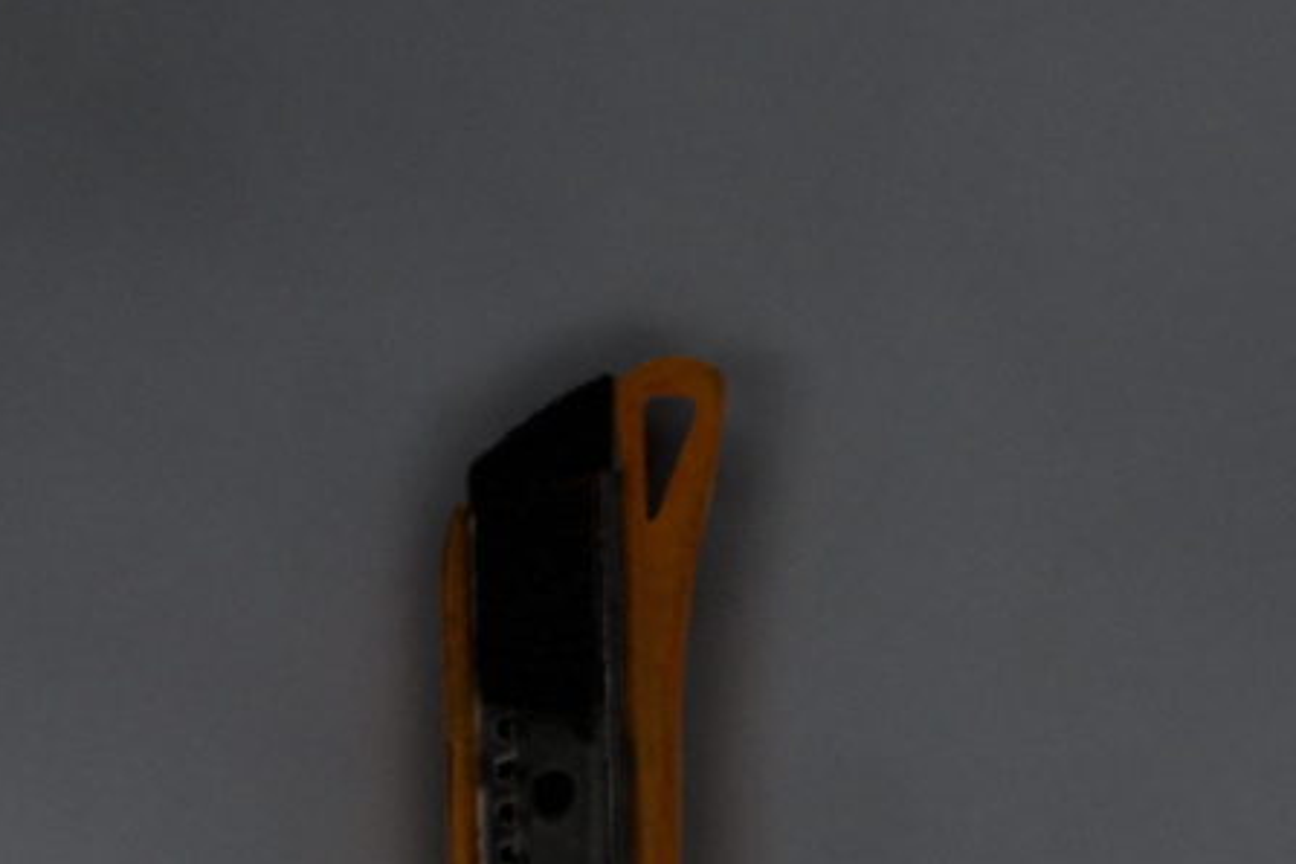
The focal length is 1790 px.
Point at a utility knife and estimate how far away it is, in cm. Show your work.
Location: (523, 766)
Edges: (447, 807), (681, 815)
Span in pixels = √((681 − 447)² + (815 − 807)²) = 234 px
True span ≈ 3.0 cm
Distance = focal length × true span ÷ span in pixels = 1790 × 3.0 ÷ 234 = 22.9 cm
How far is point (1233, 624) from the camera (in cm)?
23.2
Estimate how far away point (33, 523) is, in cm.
24.8
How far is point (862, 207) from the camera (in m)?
0.236
